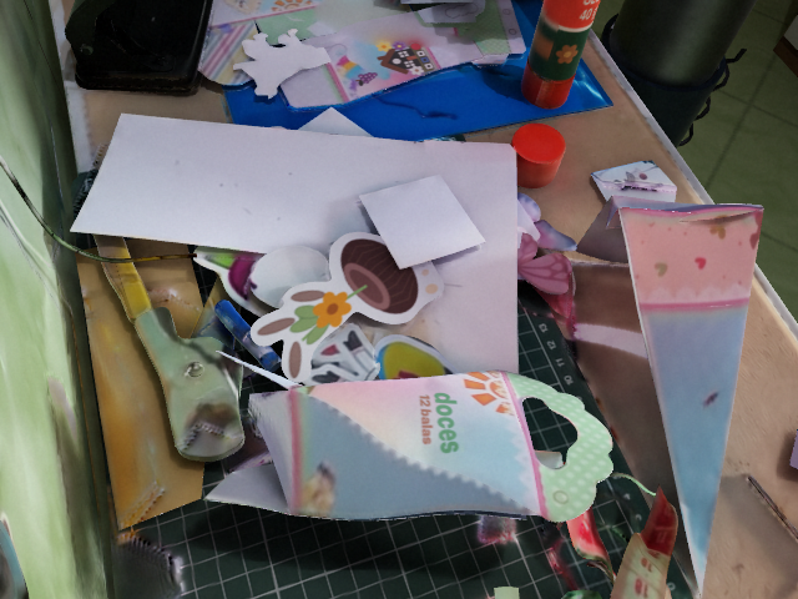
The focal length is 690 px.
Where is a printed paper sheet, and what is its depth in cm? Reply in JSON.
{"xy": [393, 45], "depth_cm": 45.2}
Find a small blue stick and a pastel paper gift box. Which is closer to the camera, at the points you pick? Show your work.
Small blue stick: at (263, 353), depth ≈ 30.7 cm
Pastel paper gift box: at (352, 433), depth ≈ 24.9 cm
Comparison: 24.9 < 30.7
Closer to the camera: pastel paper gift box
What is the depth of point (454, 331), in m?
0.329
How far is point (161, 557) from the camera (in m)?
0.283
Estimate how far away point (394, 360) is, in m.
0.313
